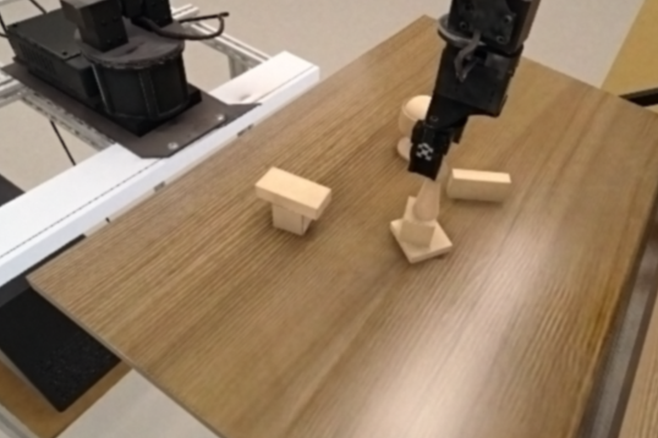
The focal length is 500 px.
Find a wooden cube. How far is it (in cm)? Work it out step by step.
Position in the image: (300, 224)
Edge pixels: (272, 214), (306, 228)
Apparent size = √((306 − 272)² + (228 − 214)²) = 37 px
Physical size ≈ 3.3 cm
Depth = focal length × physical size / apparent size = 500 × 3.3 / 37 = 44.6 cm
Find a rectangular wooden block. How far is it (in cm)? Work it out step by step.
Position in the image: (310, 204)
Edge pixels: (260, 179), (326, 205)
Apparent size = √((326 − 260)² + (205 − 179)²) = 71 px
Physical size ≈ 6.2 cm
Depth = focal length × physical size / apparent size = 500 × 6.2 / 71 = 43.7 cm
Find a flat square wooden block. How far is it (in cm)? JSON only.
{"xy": [414, 250], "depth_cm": 45.2}
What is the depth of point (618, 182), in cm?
57.4
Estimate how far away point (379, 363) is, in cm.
38.3
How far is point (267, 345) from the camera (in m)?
0.380
